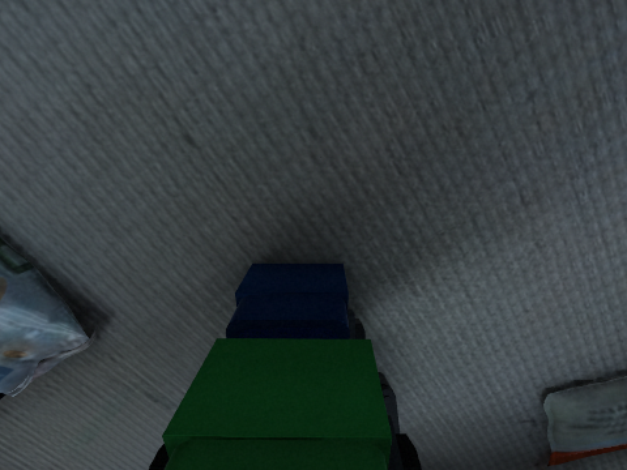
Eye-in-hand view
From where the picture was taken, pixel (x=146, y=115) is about 15cm away.
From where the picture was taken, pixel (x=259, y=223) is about 17cm away.
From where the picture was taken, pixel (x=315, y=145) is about 15cm away.
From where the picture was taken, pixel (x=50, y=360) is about 20cm away.
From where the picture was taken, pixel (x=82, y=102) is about 15cm away.
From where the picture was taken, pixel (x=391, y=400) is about 16cm away.
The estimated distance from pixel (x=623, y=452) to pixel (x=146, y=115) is 49cm.
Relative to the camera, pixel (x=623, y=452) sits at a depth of 23cm.
